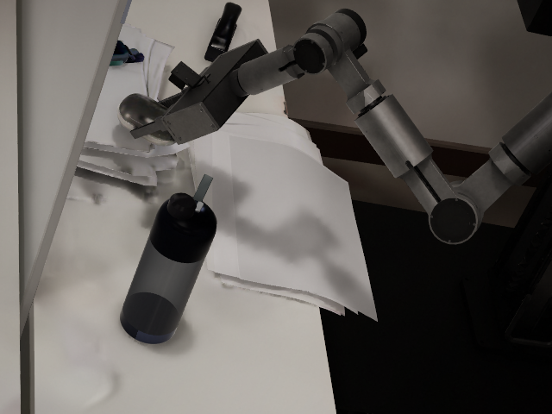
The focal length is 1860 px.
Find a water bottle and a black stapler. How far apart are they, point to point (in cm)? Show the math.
Water bottle: pixel (146, 314), depth ≈ 234.5 cm
Black stapler: pixel (230, 17), depth ≈ 288.3 cm
Gap across the image ≈ 43.9 cm
Depth gap = 288.3 - 234.5 = 53.8 cm
Total distance = sqrt(gap across the image^2 + depth gap^2) = sqrt(43.9^2 + 53.8^2) = 69.4 cm
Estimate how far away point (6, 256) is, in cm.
241.5
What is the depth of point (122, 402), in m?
2.296
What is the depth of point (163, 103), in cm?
254.9
